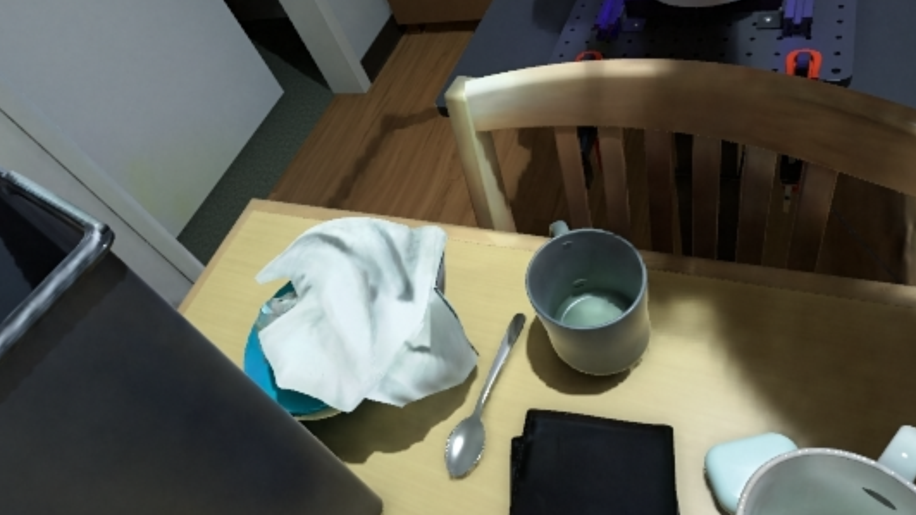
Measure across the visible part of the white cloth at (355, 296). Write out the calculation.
Physical size ~ 15.6 cm
Endpoints: (335, 218), (383, 402)
Size in pixels = sqrt((383 - 335)**2 + (402 - 218)**2) = 190 px
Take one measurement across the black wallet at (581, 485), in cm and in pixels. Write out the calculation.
Physical size ~ 11.3 cm
Endpoints: (509, 484), (676, 488)
Size in pixels = sqrt((676 - 509)**2 + (488 - 484)**2) = 167 px
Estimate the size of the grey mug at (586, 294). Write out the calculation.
Physical size ~ 11.4 cm
Endpoints: (582, 229), (592, 373)
Size in pixels = sqrt((592 - 582)**2 + (373 - 229)**2) = 144 px
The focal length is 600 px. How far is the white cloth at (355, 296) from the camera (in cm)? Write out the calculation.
Depth = focal length * physical size / size in pixels = 600 * 15.6 / 190 = 49.3 cm
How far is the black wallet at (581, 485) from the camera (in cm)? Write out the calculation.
Depth = focal length * physical size / size in pixels = 600 * 11.3 / 167 = 40.6 cm
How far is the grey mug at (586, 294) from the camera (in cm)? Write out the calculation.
Depth = focal length * physical size / size in pixels = 600 * 11.4 / 144 = 47.5 cm
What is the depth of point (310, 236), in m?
0.53
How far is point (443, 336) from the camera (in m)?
0.48
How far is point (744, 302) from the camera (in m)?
0.48
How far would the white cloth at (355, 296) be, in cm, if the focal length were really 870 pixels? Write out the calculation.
Depth = focal length * physical size / size in pixels = 870 * 15.6 / 190 = 71.4 cm
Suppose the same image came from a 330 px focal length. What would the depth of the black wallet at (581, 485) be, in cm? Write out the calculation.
Depth = focal length * physical size / size in pixels = 330 * 11.3 / 167 = 22.3 cm
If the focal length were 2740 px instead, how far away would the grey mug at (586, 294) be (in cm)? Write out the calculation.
Depth = focal length * physical size / size in pixels = 2740 * 11.4 / 144 = 216.9 cm
